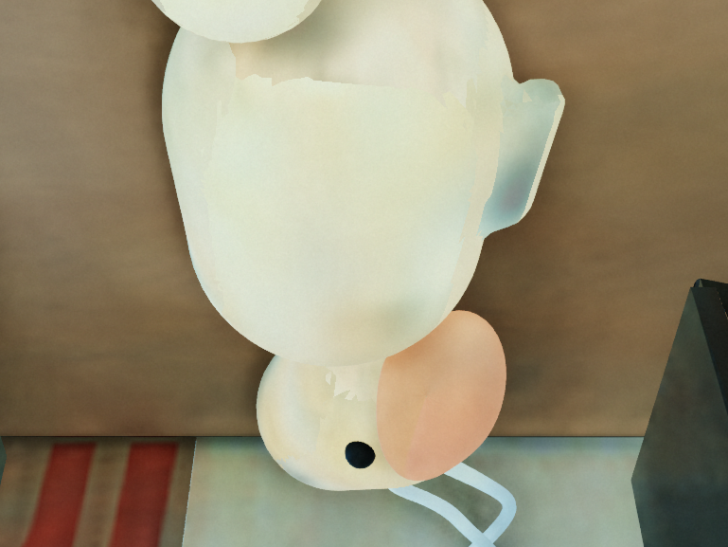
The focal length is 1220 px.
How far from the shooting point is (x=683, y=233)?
13.7 cm

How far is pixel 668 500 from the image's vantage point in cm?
9.2

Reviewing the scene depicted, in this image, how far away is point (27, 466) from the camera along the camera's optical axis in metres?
0.164

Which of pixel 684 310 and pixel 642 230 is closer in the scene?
pixel 684 310

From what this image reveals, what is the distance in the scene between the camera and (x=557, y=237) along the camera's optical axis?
0.137 m

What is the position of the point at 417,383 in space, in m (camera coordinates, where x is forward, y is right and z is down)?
(0.114, 0.005, 0.010)

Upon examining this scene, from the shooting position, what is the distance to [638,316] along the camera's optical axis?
0.482ft

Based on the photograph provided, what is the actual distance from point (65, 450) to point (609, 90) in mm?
89

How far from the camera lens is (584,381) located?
15.6 centimetres

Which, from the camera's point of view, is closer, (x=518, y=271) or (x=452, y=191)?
(x=452, y=191)

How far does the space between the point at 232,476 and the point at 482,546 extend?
35 millimetres

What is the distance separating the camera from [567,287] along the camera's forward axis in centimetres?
14.3

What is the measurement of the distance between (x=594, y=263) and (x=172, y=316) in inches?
1.96

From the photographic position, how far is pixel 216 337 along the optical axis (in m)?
0.149

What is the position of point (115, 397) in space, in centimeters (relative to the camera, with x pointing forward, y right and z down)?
(15.7, -3.2, 1.6)

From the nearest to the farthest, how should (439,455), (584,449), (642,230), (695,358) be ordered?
(695,358) → (439,455) → (642,230) → (584,449)

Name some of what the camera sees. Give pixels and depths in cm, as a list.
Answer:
- small cream toy (313,119): 9.1 cm

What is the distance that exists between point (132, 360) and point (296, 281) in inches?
2.22
